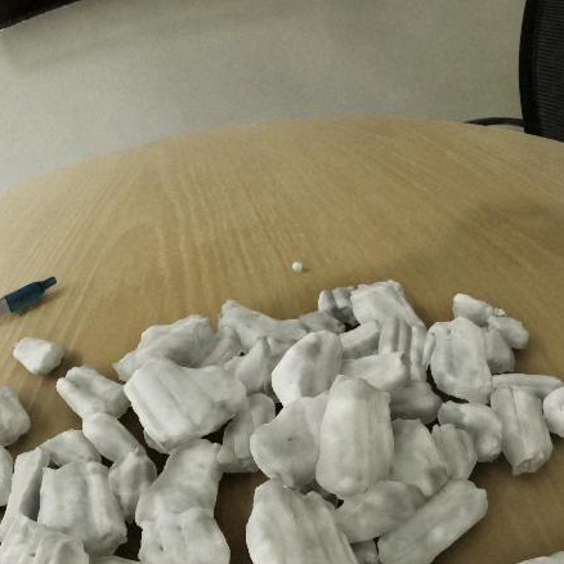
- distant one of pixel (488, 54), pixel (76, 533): pixel (488, 54)
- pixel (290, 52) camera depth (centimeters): 125.2
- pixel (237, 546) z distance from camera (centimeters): 10.8
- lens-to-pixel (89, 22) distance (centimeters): 110.6
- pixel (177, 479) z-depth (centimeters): 11.8
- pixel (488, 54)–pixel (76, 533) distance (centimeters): 161.2
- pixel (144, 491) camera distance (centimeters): 11.7
